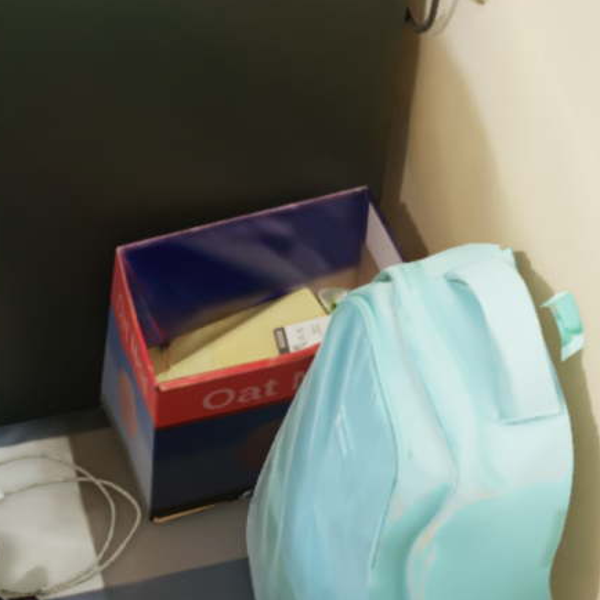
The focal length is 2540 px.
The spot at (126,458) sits 9 feet from the camera.
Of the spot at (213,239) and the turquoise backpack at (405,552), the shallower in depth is the turquoise backpack at (405,552).
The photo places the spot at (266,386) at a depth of 8 feet.
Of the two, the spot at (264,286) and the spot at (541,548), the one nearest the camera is the spot at (541,548).
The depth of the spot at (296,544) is 8 feet.
